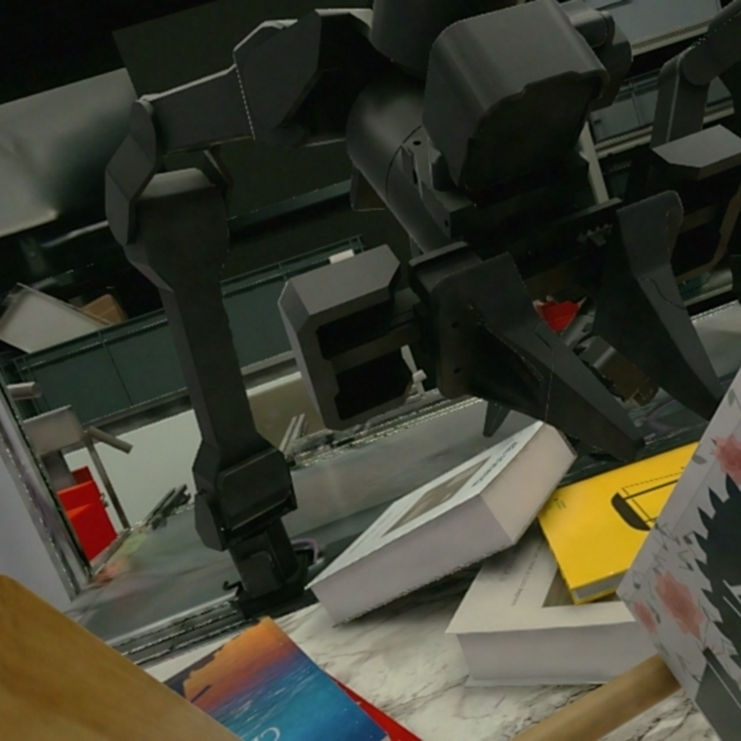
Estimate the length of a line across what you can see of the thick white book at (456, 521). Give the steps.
Physical span ≈ 25.0 cm
Edge pixels: (319, 599), (577, 454)
Span in pixels = √((577 - 319)² + (599 - 454)²) = 296 px
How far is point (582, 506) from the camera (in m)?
0.499
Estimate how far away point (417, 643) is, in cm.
49.8
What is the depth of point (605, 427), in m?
0.203
